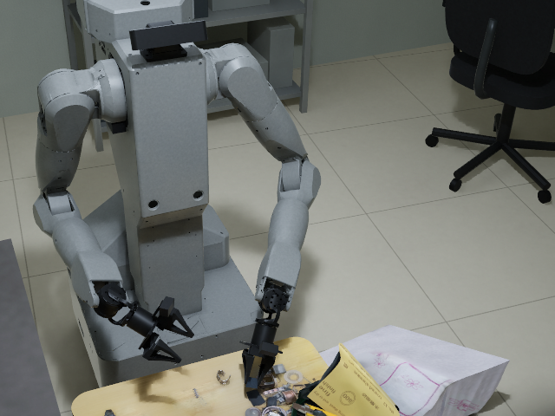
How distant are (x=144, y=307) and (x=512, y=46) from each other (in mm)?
1687

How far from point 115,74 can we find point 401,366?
113.4 centimetres

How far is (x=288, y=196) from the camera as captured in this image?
2.305m

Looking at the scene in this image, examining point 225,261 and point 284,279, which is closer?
point 284,279

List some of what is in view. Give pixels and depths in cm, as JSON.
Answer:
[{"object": "yellow sandpaper sheet", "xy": [352, 393], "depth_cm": 199.7}]

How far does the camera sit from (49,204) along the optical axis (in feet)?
7.288

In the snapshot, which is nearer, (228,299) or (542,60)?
(228,299)

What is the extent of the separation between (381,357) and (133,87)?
109.0 cm

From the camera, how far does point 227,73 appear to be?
2.057m

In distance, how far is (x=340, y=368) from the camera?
2042 millimetres

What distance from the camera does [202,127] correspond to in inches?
79.21

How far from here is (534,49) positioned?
2.992 metres

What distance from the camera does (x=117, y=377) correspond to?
2.295 m

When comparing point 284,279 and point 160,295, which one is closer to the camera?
point 284,279

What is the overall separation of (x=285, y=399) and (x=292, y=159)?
2.224ft

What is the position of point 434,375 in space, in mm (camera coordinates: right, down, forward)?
(439, 470, 2294)

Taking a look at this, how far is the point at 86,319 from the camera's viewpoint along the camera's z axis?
238.8 cm

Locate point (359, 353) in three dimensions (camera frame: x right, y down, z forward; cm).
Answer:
(24.4, 43.3, 243.9)
